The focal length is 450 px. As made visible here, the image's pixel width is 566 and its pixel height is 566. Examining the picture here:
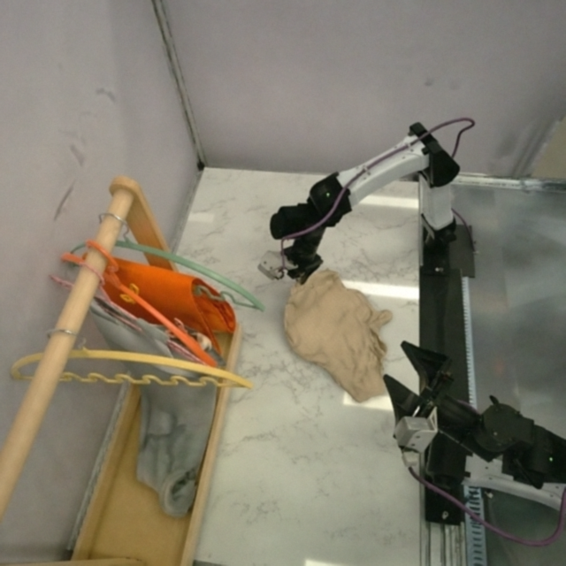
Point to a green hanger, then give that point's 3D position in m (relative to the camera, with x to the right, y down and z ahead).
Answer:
(149, 249), at (-0.214, -0.053, 0.720)

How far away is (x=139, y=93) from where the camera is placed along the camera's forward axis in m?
1.10

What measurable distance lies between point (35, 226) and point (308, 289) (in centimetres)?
63.6

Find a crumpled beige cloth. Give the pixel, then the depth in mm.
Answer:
(340, 315), 1193 mm

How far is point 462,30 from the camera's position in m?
1.07

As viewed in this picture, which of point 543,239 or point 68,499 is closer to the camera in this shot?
point 68,499

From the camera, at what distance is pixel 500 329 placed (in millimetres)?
1156

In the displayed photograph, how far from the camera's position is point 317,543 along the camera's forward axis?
934mm

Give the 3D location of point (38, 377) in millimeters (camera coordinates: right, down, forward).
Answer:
(-295, 114, 543)

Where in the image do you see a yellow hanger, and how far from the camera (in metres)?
(123, 356), 0.628 metres

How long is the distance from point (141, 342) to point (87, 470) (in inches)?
17.72

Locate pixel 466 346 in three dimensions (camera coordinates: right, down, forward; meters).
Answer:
(0.462, 0.159, 1.133)

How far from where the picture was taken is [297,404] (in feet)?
3.56

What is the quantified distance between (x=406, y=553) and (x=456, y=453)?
0.791 feet

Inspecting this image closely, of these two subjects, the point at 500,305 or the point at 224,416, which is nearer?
the point at 224,416

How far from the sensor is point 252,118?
138.7 centimetres

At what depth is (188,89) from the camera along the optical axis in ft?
4.37

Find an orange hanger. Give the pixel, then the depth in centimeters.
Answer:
(201, 355), 74.7 centimeters

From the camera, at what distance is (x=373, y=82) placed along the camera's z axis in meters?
1.22

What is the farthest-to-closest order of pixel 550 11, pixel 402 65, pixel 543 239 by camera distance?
pixel 543 239 → pixel 402 65 → pixel 550 11

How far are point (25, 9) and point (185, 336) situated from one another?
22.58 inches
